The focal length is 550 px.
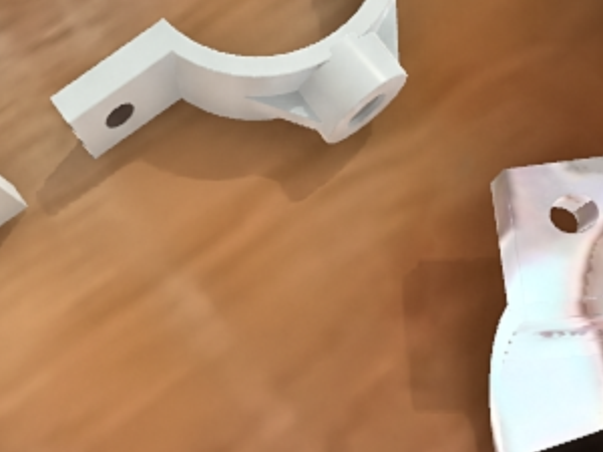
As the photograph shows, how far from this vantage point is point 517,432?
0.311ft

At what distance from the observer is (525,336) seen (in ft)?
0.291

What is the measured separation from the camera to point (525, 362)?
3.66 inches

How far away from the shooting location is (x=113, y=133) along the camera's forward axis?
0.099 m

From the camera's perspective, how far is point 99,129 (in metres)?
0.094

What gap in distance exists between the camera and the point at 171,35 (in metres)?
0.092

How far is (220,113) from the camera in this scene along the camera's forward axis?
10.5cm
